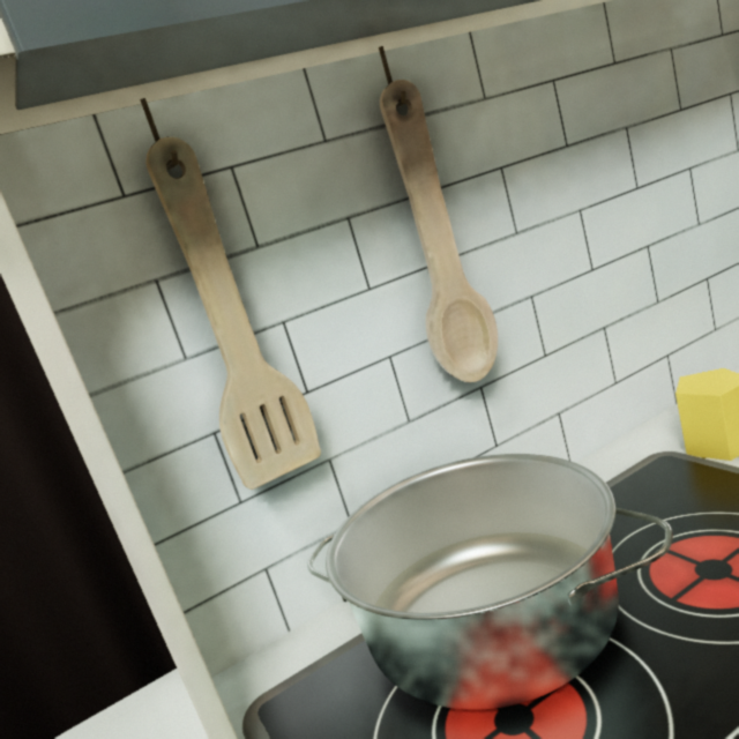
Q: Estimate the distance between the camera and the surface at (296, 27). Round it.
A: 23 cm
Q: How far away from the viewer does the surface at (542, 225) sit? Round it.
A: 39 cm
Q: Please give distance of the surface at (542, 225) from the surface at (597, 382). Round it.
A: 11 cm
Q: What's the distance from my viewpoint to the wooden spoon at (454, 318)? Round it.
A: 35 cm
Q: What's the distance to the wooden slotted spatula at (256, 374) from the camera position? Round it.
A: 30 cm
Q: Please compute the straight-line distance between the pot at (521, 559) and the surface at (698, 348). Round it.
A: 22 cm
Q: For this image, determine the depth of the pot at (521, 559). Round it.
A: 33 cm
